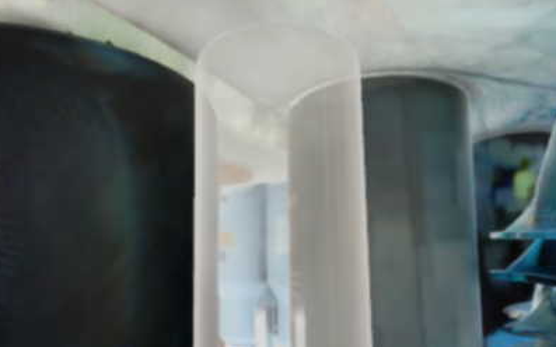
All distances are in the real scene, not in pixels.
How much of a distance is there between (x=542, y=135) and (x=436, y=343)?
0.514 feet

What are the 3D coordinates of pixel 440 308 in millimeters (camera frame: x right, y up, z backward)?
(58, -49, -132)

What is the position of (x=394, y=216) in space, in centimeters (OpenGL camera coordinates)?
(4.2, -1.6, -13.7)

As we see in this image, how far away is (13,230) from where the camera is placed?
0.088 meters

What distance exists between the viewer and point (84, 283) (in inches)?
3.64

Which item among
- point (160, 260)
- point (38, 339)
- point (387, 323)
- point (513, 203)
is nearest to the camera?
point (38, 339)

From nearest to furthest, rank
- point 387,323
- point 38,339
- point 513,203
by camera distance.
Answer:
point 38,339 → point 387,323 → point 513,203

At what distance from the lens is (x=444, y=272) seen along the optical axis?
0.444ft

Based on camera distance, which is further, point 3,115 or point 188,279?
point 188,279

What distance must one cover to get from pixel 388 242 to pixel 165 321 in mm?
80

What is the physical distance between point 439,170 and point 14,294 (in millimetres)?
136

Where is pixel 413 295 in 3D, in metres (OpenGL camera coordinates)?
(0.048, -0.044, -0.131)

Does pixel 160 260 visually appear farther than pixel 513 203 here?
No

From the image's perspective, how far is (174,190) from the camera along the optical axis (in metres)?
0.114

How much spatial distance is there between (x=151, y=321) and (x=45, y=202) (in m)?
0.041

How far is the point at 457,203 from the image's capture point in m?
0.144

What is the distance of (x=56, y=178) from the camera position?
93 mm

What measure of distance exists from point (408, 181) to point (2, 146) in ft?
0.401

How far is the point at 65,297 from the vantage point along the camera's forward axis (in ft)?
0.294

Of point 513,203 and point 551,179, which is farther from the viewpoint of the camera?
point 513,203

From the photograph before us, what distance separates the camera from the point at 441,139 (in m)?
0.145

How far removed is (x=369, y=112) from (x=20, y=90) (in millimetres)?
109

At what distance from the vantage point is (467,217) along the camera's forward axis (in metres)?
0.147
